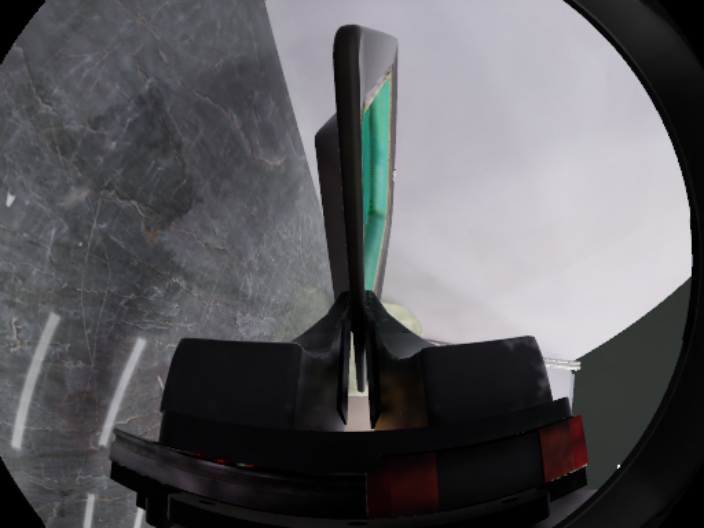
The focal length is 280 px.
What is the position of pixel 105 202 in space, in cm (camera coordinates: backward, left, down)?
(-14.1, 17.7, -4.4)

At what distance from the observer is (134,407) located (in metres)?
0.175

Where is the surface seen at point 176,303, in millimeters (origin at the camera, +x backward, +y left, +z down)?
(-228, 167, 37)

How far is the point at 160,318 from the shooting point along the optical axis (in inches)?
8.22

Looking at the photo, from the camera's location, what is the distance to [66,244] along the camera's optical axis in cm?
11.5

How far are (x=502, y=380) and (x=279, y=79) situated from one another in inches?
15.39

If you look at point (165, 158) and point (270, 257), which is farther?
point (270, 257)

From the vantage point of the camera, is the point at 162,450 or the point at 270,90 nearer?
the point at 162,450

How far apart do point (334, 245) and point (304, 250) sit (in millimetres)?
355

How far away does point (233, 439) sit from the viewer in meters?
0.027

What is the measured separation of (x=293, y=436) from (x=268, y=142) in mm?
355

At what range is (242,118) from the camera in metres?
0.263

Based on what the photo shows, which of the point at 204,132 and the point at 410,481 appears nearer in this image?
the point at 410,481

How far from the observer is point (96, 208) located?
135mm

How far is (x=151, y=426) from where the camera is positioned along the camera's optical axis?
7.63 inches

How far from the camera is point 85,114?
104mm

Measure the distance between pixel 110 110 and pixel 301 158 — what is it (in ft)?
1.009
